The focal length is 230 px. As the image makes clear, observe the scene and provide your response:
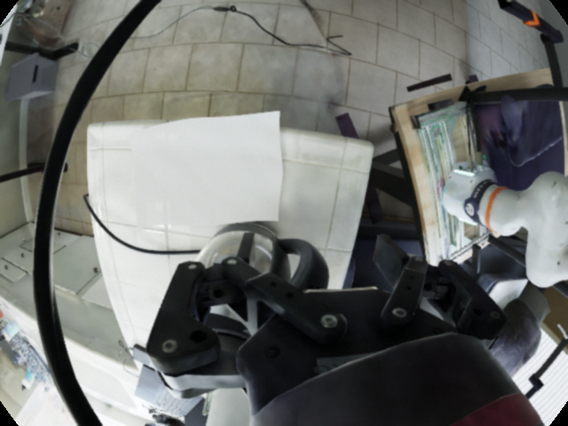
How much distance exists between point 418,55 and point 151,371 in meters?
2.055

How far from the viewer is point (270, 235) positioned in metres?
0.380

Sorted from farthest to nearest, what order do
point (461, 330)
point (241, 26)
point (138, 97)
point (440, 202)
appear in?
point (138, 97), point (241, 26), point (440, 202), point (461, 330)

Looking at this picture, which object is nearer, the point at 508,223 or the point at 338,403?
the point at 338,403

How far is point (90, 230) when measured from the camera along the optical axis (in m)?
1.387

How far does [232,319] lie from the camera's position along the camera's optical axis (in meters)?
0.204

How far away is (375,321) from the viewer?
2.96 inches

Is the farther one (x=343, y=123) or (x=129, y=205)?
(x=343, y=123)

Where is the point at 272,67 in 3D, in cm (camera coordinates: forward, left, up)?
(112.8, 6.6, 80.4)

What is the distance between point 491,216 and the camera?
1.284 ft

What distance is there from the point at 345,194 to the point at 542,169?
0.780 m

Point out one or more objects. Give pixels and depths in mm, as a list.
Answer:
- dark bag (520, 122): 347 mm
- white paper sheet (179, 162): 371 mm
- kettle stand cable (177, 252): 419 mm

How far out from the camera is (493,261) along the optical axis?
107.0 cm

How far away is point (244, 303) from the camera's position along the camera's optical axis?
0.368ft

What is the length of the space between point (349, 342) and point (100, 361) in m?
1.030

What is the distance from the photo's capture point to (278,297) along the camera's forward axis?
0.257ft

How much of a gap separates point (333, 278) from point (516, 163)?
59.6cm

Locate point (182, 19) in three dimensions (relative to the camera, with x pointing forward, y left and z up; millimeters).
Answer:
(989, 620, 1183)
